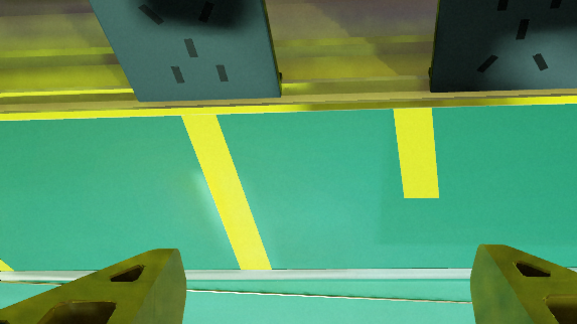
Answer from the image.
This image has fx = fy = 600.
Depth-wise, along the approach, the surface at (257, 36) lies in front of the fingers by 5.7 cm.
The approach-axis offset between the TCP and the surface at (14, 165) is 13.9 cm.
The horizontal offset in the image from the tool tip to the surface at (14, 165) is 15.3 cm to the left.
